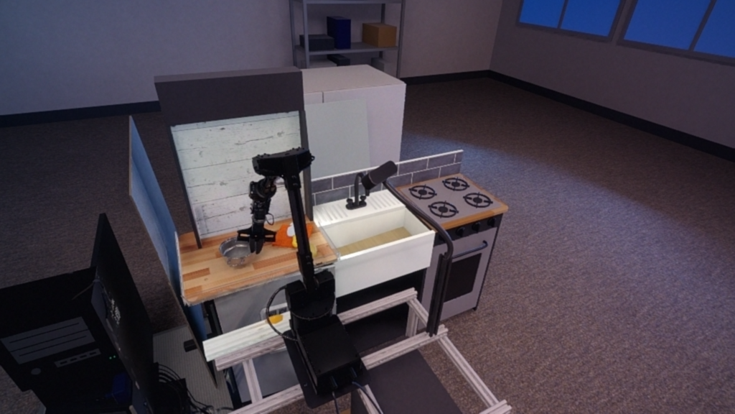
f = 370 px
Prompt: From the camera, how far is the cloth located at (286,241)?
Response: 3.5 ft

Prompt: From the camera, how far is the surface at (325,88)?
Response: 5.8 ft

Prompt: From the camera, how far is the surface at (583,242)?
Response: 6.6 ft

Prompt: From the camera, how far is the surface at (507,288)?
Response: 5.5 ft

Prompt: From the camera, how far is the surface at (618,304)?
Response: 5.4 ft

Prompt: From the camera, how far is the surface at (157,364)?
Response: 4.2 ft

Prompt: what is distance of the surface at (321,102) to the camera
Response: 5.7 ft

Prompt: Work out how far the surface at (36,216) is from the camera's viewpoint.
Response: 6.7 ft

